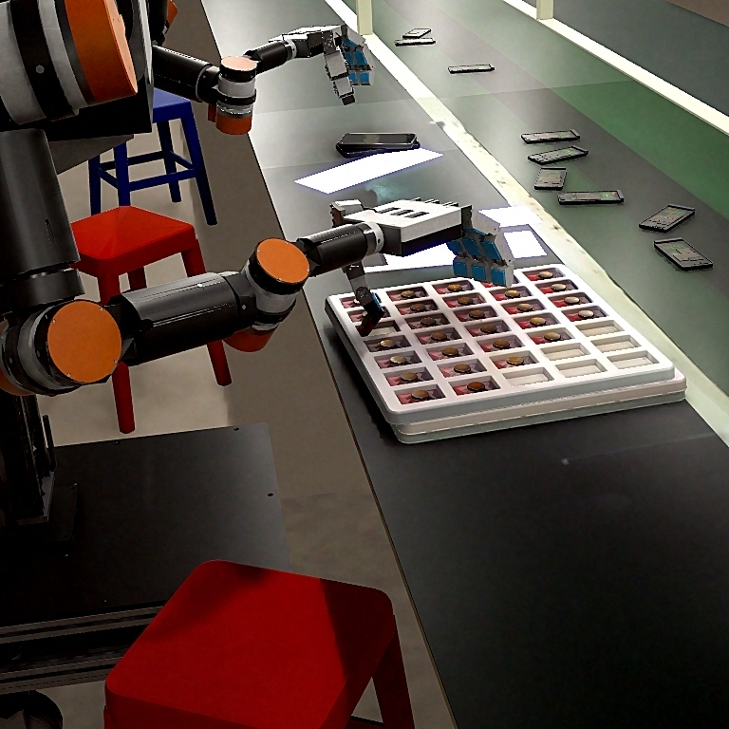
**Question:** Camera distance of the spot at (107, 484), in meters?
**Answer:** Depth: 2.12 m.

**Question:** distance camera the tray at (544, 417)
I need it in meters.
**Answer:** Roughly 1.46 m from the viewpoint.

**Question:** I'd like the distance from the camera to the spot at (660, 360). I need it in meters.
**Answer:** Around 1.50 m.

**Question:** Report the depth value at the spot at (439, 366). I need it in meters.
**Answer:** Roughly 1.52 m.

